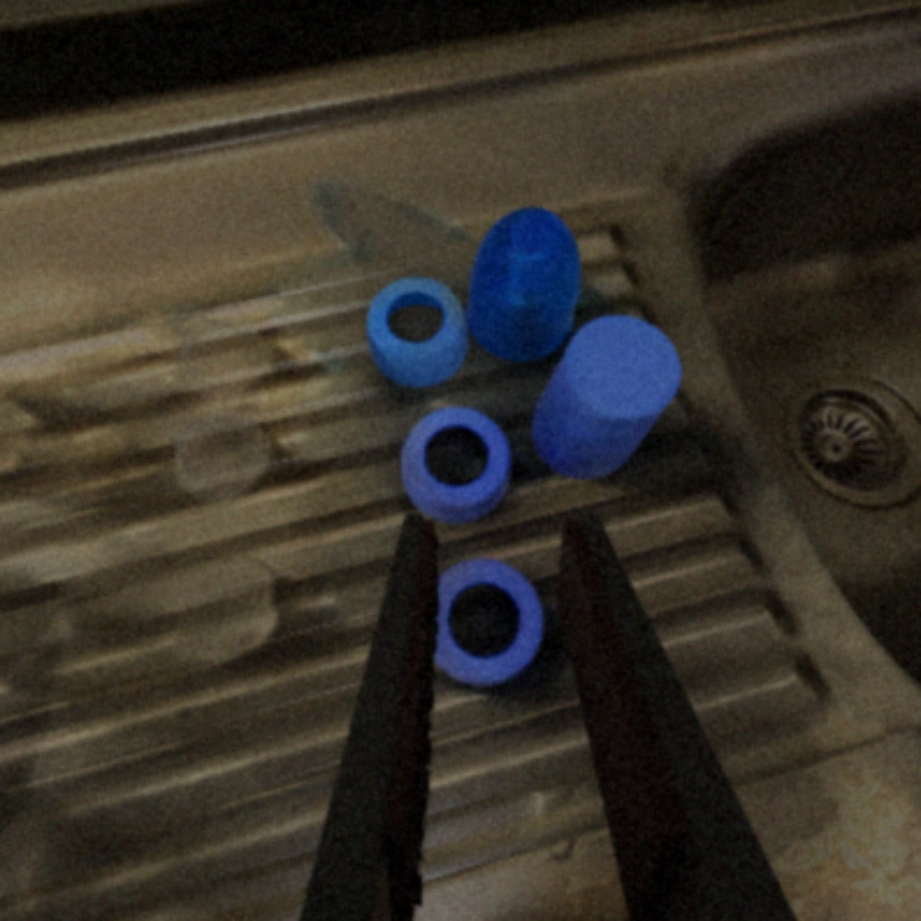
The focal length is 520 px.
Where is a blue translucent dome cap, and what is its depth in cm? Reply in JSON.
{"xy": [534, 247], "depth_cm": 18.7}
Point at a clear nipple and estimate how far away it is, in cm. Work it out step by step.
Location: (223, 453)
Opposite edges: (216, 412), (216, 500)
Apparent span = 500 - 412 = 88 px
Actual span ≈ 3.5 cm
Distance from the camera = focal length · actual span / apparent span = 520 · 3.5 / 88 = 20.7 cm
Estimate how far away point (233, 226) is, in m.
0.258
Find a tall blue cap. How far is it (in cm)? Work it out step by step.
Location: (599, 372)
Opposite edges: (554, 371), (651, 424)
Apparent span = √((651 - 554)² + (424 - 371)²) = 111 px
Actual span ≈ 3.6 cm
Distance from the camera = focal length · actual span / apparent span = 520 · 3.6 / 111 = 16.9 cm
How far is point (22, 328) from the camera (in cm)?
23.9
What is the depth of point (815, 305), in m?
0.437
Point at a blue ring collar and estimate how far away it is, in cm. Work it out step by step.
Location: (527, 597)
Opposite edges: (485, 686), (493, 559)
Apparent span = √((493 - 485)² + (686 - 559)²) = 127 px
Actual span ≈ 4.1 cm
Distance from the camera = focal length · actual span / apparent span = 520 · 4.1 / 127 = 16.8 cm
